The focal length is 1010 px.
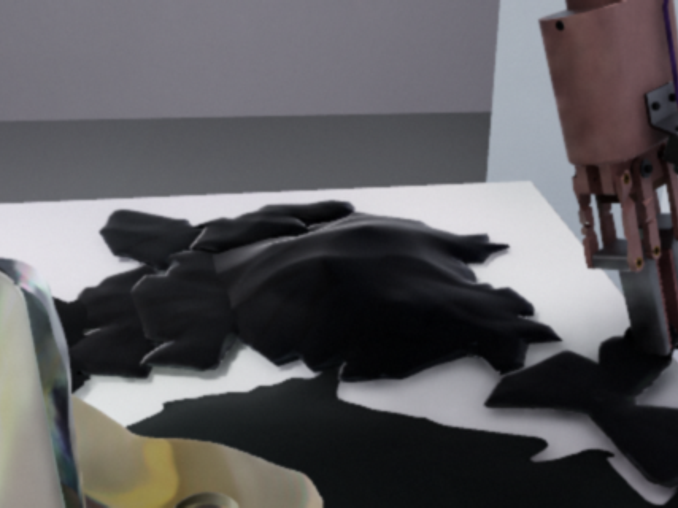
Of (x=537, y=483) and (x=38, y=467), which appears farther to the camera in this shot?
(x=537, y=483)

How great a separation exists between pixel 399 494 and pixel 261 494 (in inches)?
6.62

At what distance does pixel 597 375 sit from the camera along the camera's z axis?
1.908ft

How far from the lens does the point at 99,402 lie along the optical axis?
22.40 inches

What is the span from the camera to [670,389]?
1.917 ft

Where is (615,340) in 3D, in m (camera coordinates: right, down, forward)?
(0.166, 0.052, 0.605)

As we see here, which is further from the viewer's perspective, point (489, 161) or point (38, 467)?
point (489, 161)

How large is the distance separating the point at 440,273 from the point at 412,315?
66mm

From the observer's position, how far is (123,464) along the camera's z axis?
0.32 meters

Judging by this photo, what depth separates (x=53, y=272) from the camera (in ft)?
2.35

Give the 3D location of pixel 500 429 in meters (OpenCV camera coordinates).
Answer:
(0.088, 0.096, 0.548)

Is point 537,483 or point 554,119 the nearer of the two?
point 537,483

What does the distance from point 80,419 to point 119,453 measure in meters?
0.02

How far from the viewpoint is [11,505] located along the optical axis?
0.22m

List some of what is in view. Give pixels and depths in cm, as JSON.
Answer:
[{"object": "black fabric scrap", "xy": [194, 305], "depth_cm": 64.7}, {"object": "black fabric bow", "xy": [573, 384], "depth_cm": 57.3}]

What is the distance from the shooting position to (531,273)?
717 mm

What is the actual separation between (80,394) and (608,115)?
1.086ft

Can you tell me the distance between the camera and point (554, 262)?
734 mm
